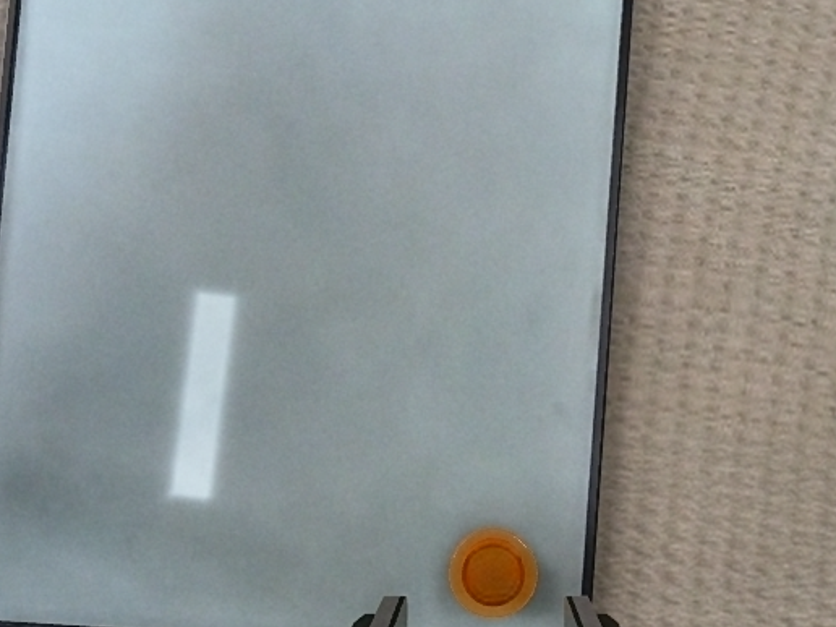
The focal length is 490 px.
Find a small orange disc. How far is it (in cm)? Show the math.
Location: (490, 556)
Edge pixels: (449, 572), (537, 572)
Span in pixels = 537 - 449 = 88 px
Physical span ≈ 3.0 cm
Distance = focal length * physical span / span in pixels = 490 * 3.0 / 88 = 16.7 cm
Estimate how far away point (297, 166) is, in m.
0.179
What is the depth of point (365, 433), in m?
0.176
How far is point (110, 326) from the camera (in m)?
0.178
